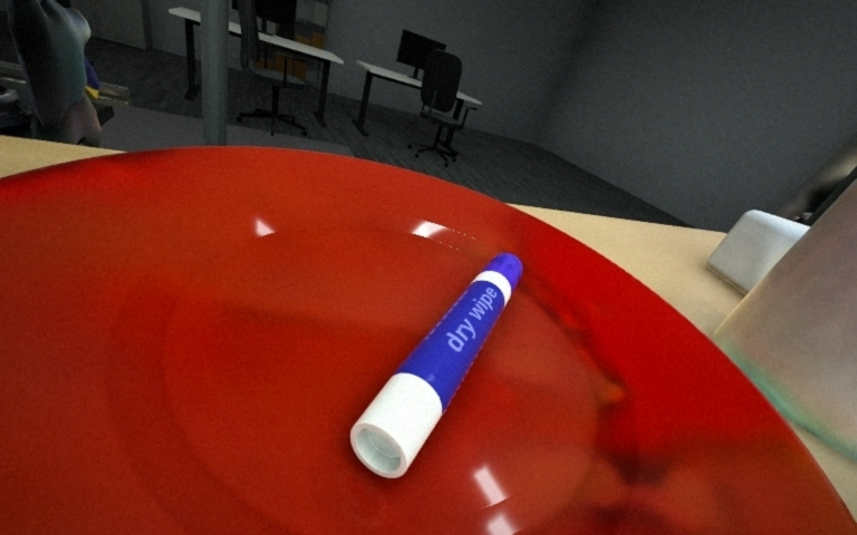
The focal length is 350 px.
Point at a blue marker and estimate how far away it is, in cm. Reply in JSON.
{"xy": [425, 371], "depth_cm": 9.0}
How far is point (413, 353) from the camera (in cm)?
9.9
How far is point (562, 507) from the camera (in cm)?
8.9
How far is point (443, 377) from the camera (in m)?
0.092
